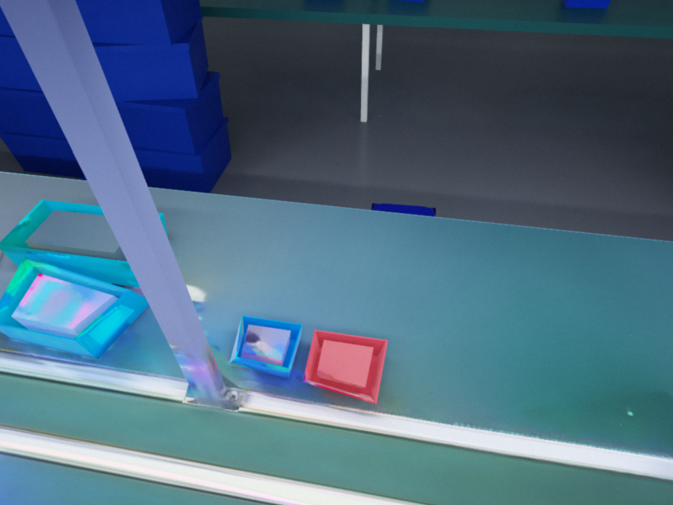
Query: How far back from the lens is point [76, 211]?
(A) 1.33m (B) 2.62m
Result: (A)
Query: Which object lies further away from the lens, point [505, 277] or point [78, 319]?
(A) point [505, 277] (B) point [78, 319]
Result: (A)
Query: Let me know whether point [198, 276] is farther from the camera than 1m.
(A) Yes (B) No
Result: (A)
Query: What's the camera's distance to point [651, 372]?
(A) 0.48m (B) 2.23m (C) 1.04m (D) 0.22m
Result: (C)
Query: Where along the depth axis is point [173, 202], counting from the camera?
(A) 0.81m (B) 0.45m (C) 1.49m
Result: (C)
